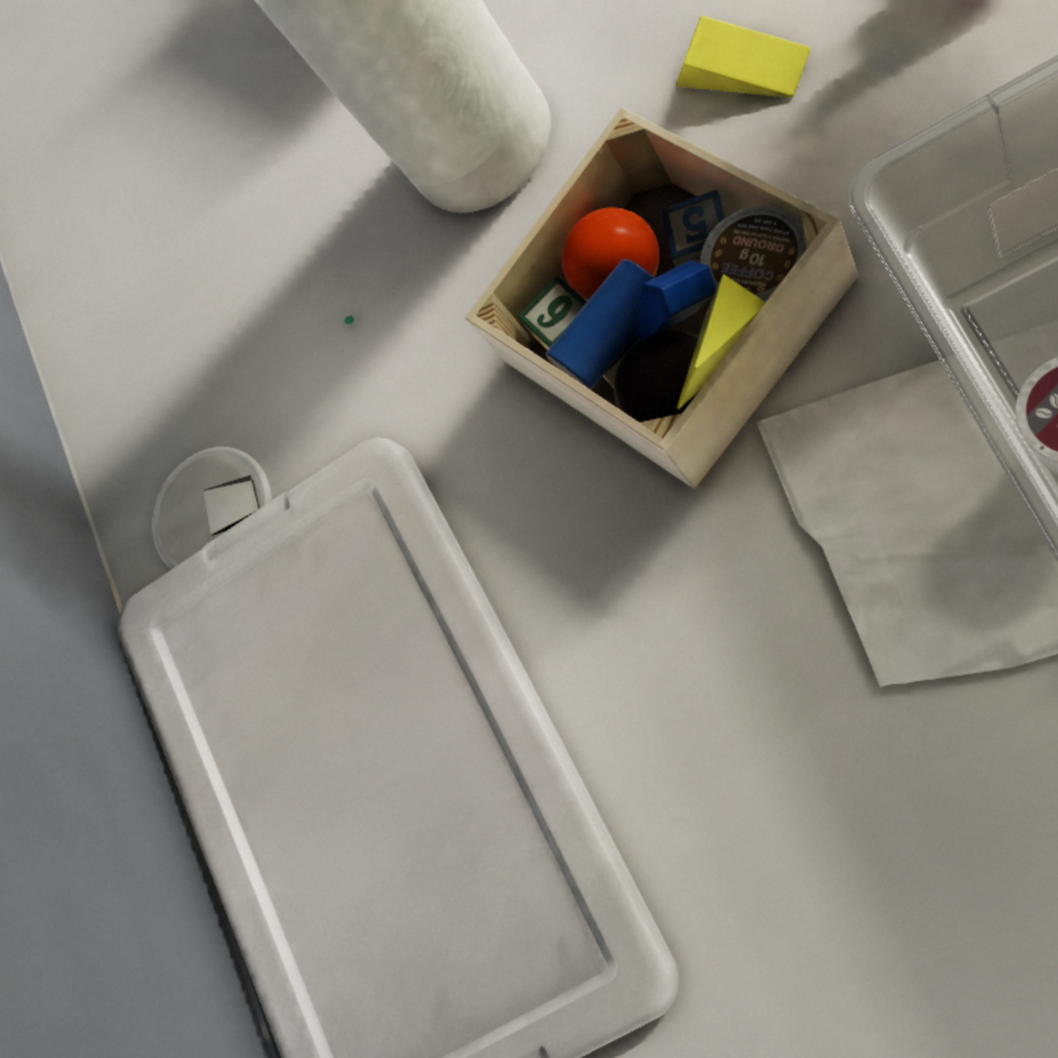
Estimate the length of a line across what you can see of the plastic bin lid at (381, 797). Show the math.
True size ≈ 20.2 cm
Opposite edges: (215, 884), (546, 713)
Size in pixels = √((546 − 215)² + (884 − 713)²) = 373 px
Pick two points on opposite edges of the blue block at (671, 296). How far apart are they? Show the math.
True size ≈ 3.9 cm
Opposite edges: (637, 314), (712, 277)
Size in pixels = √((712 − 637)² + (314 − 277)²) = 84 px
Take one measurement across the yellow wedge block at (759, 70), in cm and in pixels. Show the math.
True size ≈ 6.0 cm
Opposite edges: (688, 50), (798, 82)
Size in pixels = √((798 − 688)² + (82 − 50)²) = 115 px
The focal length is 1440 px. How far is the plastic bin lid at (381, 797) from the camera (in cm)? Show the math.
Depth = focal length × true size / size in pixels = 1440 × 20.2 / 373 = 78.0 cm
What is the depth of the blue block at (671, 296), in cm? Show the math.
Depth = focal length × true size / size in pixels = 1440 × 3.9 / 84 = 66.9 cm
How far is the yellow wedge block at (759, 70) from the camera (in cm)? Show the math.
Depth = focal length × true size / size in pixels = 1440 × 6.0 / 115 = 75.1 cm
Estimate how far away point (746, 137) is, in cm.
75.8
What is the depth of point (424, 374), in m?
0.809
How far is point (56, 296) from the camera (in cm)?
95.1
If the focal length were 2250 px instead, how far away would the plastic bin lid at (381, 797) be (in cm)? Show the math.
Depth = focal length × true size / size in pixels = 2250 × 20.2 / 373 = 121.8 cm
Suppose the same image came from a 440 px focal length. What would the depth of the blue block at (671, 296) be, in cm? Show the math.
Depth = focal length × true size / size in pixels = 440 × 3.9 / 84 = 20.4 cm
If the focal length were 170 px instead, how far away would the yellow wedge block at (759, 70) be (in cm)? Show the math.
Depth = focal length × true size / size in pixels = 170 × 6.0 / 115 = 8.9 cm
